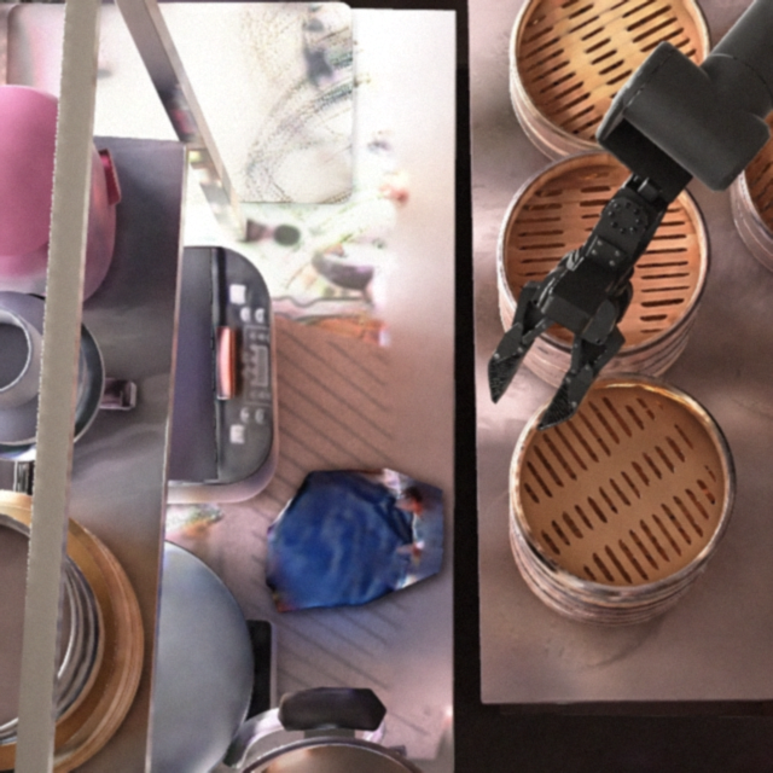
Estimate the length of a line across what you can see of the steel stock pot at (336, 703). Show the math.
Real size ≈ 11.1 cm
Edges: (277, 714), (386, 712)
Size in the image = √((386 − 277)² + (714 − 712)²) = 109 px
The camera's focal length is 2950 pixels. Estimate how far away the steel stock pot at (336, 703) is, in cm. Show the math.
Distance from the camera = focal length × real size / size in the image = 2950 × 11.1 / 109 = 300.4 cm
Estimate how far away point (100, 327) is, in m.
2.86
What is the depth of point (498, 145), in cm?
319.8
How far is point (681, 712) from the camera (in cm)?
377.9
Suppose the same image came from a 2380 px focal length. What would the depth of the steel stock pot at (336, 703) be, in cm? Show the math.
Distance from the camera = focal length × real size / size in the image = 2380 × 11.1 / 109 = 242.4 cm
